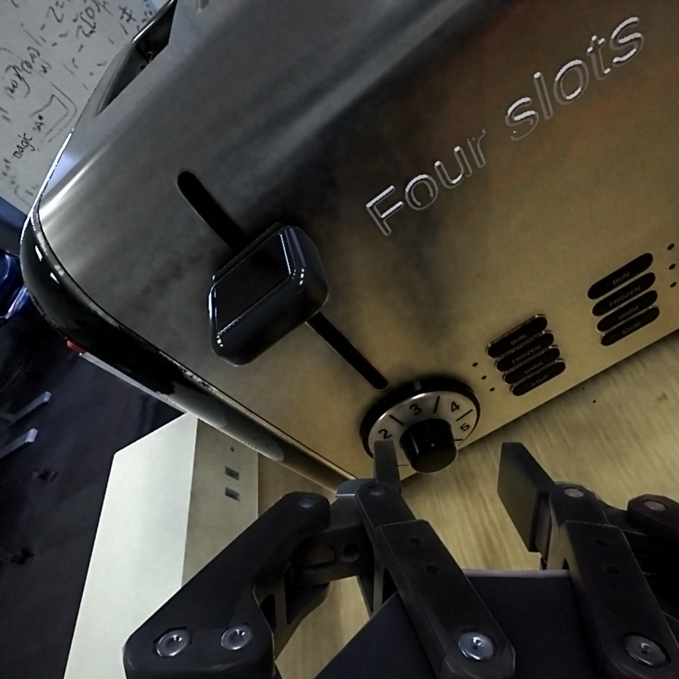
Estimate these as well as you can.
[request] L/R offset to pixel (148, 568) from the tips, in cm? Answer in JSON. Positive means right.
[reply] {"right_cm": -13.8}
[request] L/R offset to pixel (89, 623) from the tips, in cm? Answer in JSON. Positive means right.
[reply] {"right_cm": -16.9}
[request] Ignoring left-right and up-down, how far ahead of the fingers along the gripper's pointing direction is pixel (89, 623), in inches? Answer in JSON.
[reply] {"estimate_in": 1.2}
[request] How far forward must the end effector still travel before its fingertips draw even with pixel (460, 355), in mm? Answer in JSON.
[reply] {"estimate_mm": 10}
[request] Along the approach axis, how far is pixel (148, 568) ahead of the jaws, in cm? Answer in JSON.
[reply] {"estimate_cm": 3.8}
